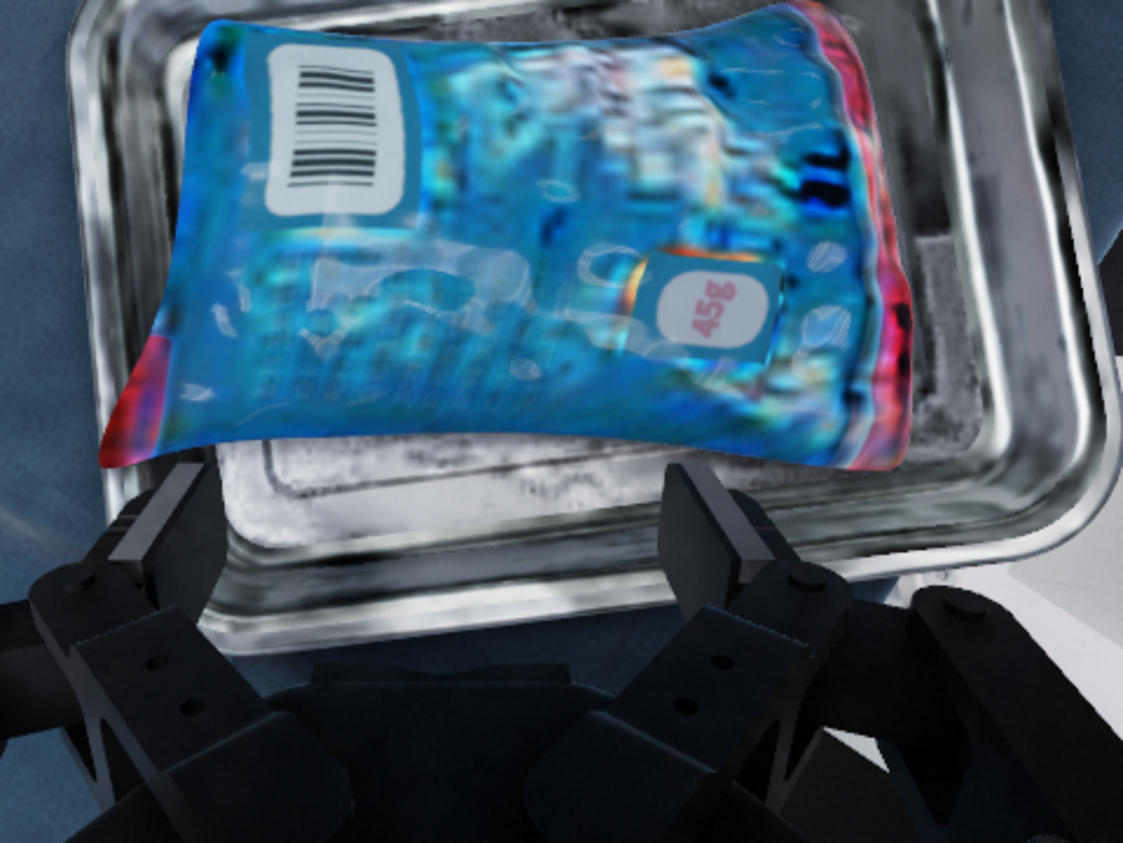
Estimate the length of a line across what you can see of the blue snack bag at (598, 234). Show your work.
True span ≈ 17.1 cm
Edges: (175, 233), (895, 235)
Span in pixels = √((895 - 175)² + (235 - 233)²) = 720 px
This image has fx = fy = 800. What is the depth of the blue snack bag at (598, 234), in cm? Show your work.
Distance = focal length · true span / span in pixels = 800 · 17.1 / 720 = 19.0 cm
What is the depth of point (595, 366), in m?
0.188
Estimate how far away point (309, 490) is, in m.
0.214
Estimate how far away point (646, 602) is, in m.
0.196
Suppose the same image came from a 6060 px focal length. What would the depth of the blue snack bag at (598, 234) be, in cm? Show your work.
Distance = focal length · true span / span in pixels = 6060 · 17.1 / 720 = 143.9 cm
